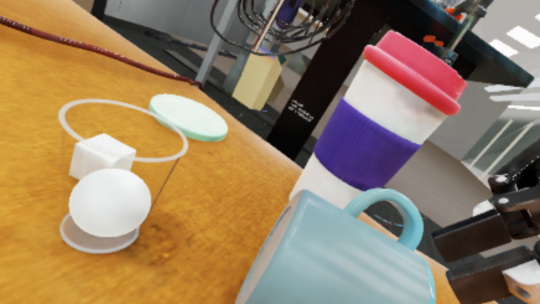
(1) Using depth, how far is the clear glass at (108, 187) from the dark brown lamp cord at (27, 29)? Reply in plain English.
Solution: The clear glass at (108, 187) and the dark brown lamp cord at (27, 29) are 26.1 cm apart.
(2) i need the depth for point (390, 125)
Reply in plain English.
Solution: The distance from the camera to point (390, 125) is 22.2 cm.
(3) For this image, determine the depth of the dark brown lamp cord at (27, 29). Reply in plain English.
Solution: Looking through the camera, the dark brown lamp cord at (27, 29) is about 30.8 cm away.
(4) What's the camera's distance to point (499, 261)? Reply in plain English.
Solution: From the look of it, point (499, 261) is 12.1 cm from the camera.
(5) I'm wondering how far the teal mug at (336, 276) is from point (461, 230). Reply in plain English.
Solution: Point (461, 230) and the teal mug at (336, 276) are 8.5 cm apart.
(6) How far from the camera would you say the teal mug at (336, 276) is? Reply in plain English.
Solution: In camera coordinates, the teal mug at (336, 276) has a depth of 12.5 cm.
